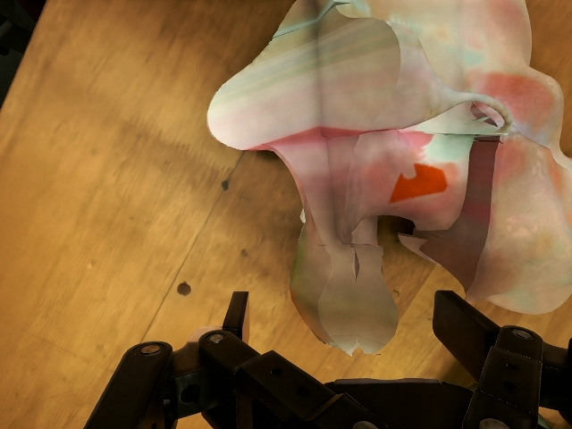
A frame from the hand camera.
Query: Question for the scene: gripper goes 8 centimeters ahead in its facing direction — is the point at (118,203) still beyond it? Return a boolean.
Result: false
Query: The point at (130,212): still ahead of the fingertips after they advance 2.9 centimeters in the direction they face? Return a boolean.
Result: true
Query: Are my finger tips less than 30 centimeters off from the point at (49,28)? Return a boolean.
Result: true
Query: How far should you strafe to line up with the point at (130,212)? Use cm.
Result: 12.5 centimeters to the left
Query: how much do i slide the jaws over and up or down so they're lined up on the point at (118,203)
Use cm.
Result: 13.3 centimeters to the left; 3.9 centimeters up
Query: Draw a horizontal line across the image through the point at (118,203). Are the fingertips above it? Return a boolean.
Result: false
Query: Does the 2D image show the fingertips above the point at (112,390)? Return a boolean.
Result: true
